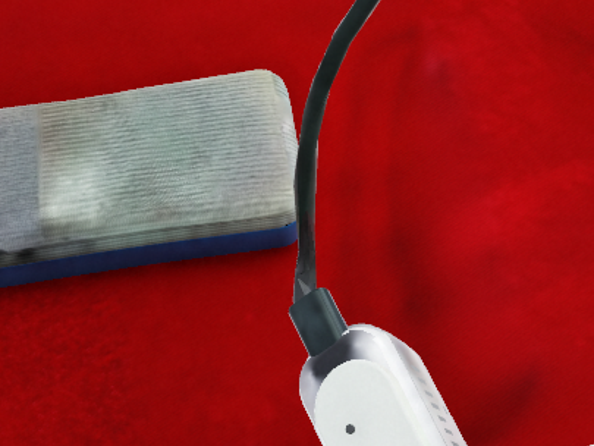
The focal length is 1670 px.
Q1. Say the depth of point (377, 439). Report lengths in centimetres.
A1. 34.5 cm.

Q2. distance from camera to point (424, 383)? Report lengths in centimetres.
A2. 36.1 cm.

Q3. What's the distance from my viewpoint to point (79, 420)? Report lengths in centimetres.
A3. 50.9 cm.

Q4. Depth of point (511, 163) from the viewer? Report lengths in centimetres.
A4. 55.2 cm.

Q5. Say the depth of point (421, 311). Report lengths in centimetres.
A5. 52.5 cm.

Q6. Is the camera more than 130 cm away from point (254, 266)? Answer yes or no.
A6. No.

